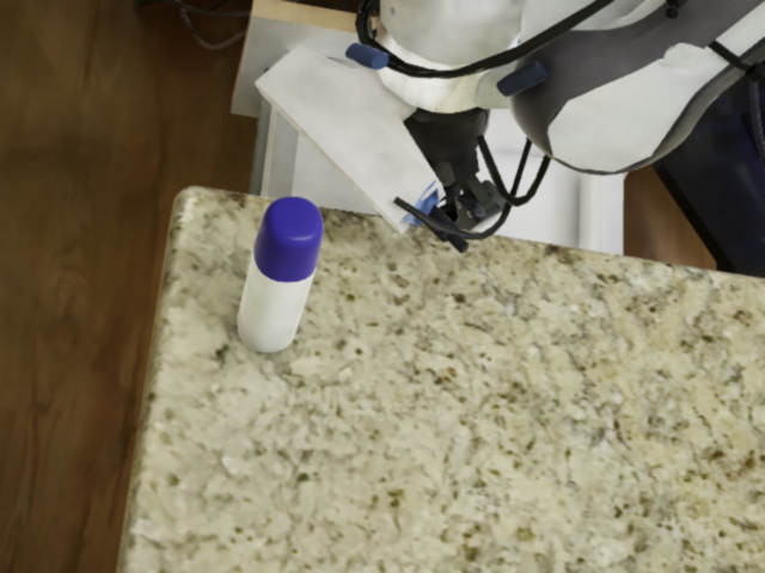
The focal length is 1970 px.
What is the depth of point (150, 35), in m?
2.31
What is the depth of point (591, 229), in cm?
137.4
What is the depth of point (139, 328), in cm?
210.7
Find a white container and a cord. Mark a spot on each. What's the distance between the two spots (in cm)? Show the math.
White container: pixel (277, 326), depth ≈ 113.7 cm
Cord: pixel (757, 130), depth ≈ 142.7 cm
Gap in the image plane ≈ 35.9 cm
Depth gap = 142.7 − 113.7 = 29.0 cm
Distance = √(gap in the image plane² + depth gap²) = √(35.9² + 29.0²) = 46.1 cm
